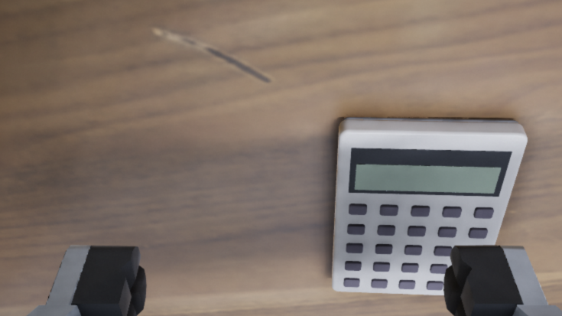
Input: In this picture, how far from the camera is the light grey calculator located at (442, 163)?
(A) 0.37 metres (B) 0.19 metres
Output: (B) 0.19 metres
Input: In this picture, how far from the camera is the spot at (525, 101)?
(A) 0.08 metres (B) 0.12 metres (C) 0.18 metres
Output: (C) 0.18 metres
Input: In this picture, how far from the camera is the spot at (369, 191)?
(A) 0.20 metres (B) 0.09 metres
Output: (A) 0.20 metres
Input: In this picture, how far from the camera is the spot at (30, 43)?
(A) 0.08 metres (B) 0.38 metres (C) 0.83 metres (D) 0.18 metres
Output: (D) 0.18 metres
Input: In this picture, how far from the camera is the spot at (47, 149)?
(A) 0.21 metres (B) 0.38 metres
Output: (A) 0.21 metres
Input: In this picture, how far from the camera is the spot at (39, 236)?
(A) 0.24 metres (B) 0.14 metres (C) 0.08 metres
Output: (A) 0.24 metres
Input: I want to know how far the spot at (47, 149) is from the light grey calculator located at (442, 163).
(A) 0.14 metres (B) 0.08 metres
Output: (A) 0.14 metres
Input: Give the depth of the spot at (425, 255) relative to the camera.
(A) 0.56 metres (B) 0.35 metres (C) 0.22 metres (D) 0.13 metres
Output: (C) 0.22 metres
